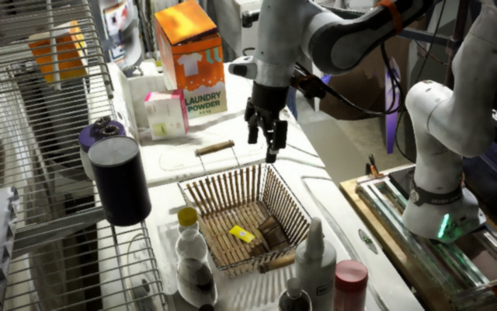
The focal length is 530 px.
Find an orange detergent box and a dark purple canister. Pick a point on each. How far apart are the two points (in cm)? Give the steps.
Orange detergent box: pixel (194, 47), depth: about 165.5 cm
Dark purple canister: pixel (108, 165), depth: about 85.8 cm
Gap across the image: about 35.6 cm
Depth gap = 165.5 - 85.8 = 79.7 cm
Distance = sqrt(gap across the image^2 + depth gap^2) = sqrt(35.6^2 + 79.7^2) = 87.3 cm
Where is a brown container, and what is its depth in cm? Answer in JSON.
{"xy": [271, 235], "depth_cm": 124.8}
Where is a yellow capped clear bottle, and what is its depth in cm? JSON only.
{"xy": [199, 274], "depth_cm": 110.7}
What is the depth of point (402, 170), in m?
1.67
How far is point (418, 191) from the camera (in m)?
1.37
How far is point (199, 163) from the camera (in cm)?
158.1
